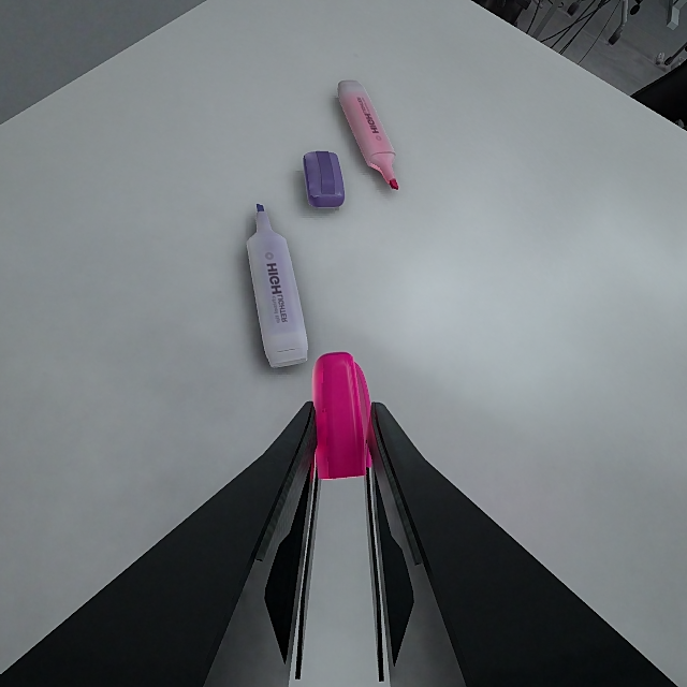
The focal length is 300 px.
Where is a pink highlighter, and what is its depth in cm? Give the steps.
Pixel: (366, 120)
Edges: (356, 141), (384, 128)
Span in pixels = sqrt((384 - 356)^2 + (141 - 128)^2) = 31 px
Real span: about 2.4 cm
Depth = focal length * real span / span in pixels = 300 * 2.4 / 31 = 23.2 cm
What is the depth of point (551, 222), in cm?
26.0
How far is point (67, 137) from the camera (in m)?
0.189
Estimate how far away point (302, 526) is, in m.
0.080
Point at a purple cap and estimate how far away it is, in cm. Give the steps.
Pixel: (325, 190)
Edges: (319, 151), (327, 208)
Span in pixels = sqrt((327 - 319)^2 + (208 - 151)^2) = 58 px
Real span: about 3.9 cm
Depth = focal length * real span / span in pixels = 300 * 3.9 / 58 = 20.2 cm
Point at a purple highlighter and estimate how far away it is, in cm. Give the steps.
Pixel: (277, 286)
Edges: (253, 288), (295, 281)
Span in pixels = sqrt((295 - 253)^2 + (288 - 281)^2) = 43 px
Real span: about 2.4 cm
Depth = focal length * real span / span in pixels = 300 * 2.4 / 43 = 16.7 cm
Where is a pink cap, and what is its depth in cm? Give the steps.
Pixel: (334, 434)
Edges: (339, 352), (344, 478)
Span in pixels = sqrt((344 - 339)^2 + (478 - 352)^2) = 126 px
Real span: about 3.6 cm
Depth = focal length * real span / span in pixels = 300 * 3.6 / 126 = 8.6 cm
